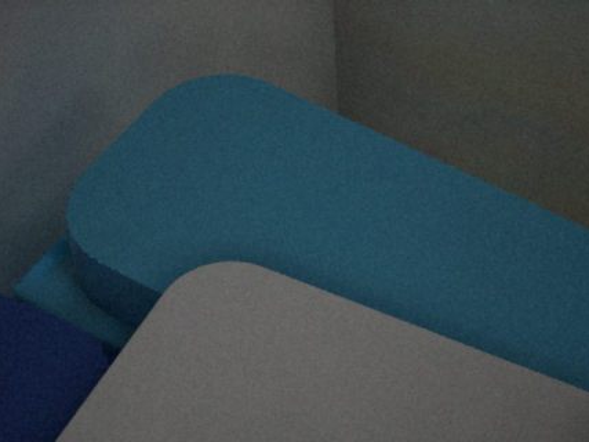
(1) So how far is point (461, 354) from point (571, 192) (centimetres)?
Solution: Straight line: 54.0 cm.
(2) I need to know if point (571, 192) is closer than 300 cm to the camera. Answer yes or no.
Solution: yes
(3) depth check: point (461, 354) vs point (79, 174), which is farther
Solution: Point (79, 174) is farther.
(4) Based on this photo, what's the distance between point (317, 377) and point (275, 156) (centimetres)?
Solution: roughly 15.3 cm
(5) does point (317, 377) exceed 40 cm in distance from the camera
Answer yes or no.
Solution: yes
